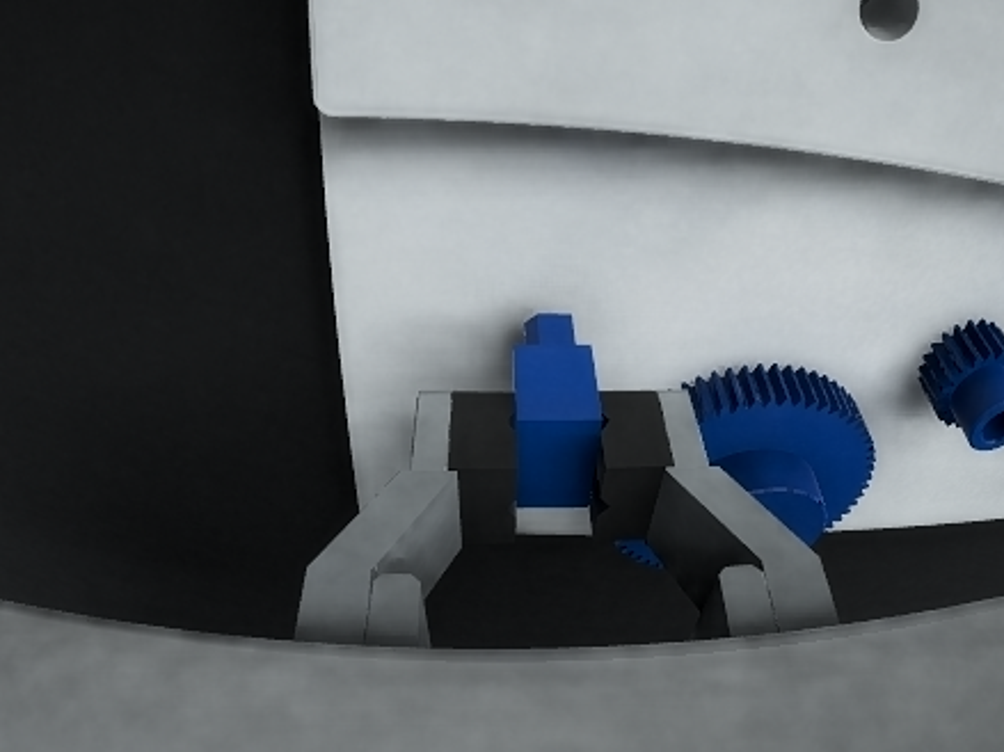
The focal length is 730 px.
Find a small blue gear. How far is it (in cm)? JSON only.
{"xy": [979, 357], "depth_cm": 12.3}
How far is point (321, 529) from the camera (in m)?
0.187
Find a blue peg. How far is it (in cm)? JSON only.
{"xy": [566, 453], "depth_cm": 10.5}
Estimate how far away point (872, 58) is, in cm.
8.5
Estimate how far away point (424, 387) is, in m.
0.143
